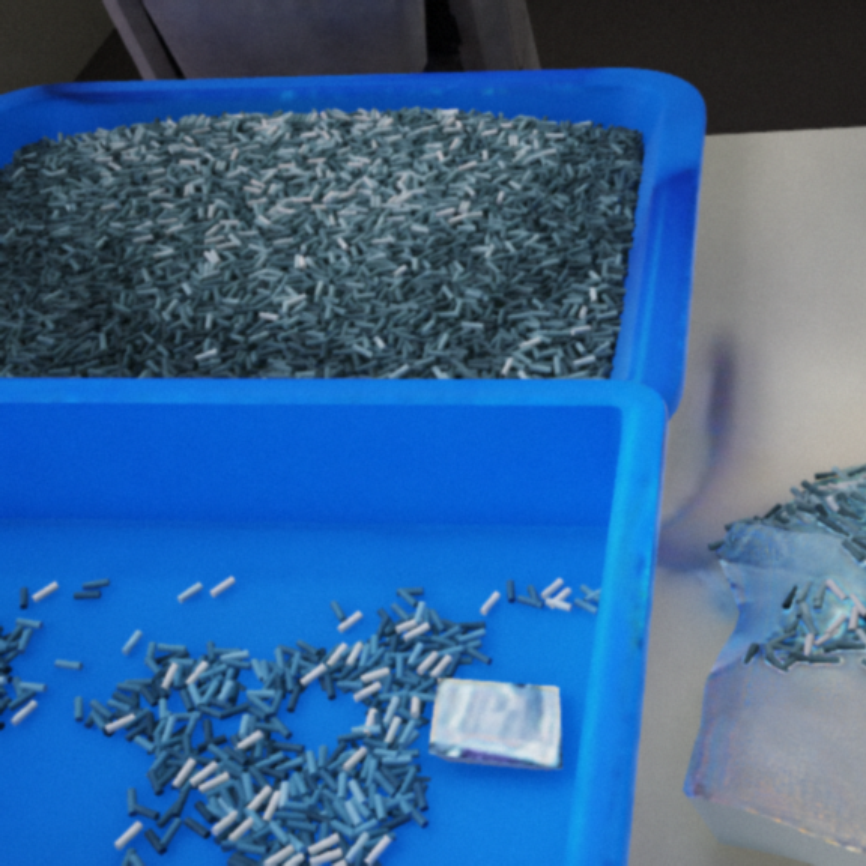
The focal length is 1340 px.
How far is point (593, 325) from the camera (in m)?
0.543
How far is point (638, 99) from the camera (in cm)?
67.0
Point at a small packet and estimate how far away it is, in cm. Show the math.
Location: (502, 719)
Opposite edges: (433, 719), (560, 729)
Apparent size = √((560 − 433)² + (729 − 719)²) = 127 px
Actual size ≈ 3.8 cm
Distance = focal length × actual size ÷ apparent size = 1340 × 3.8 ÷ 127 = 40.1 cm
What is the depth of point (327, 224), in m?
0.598
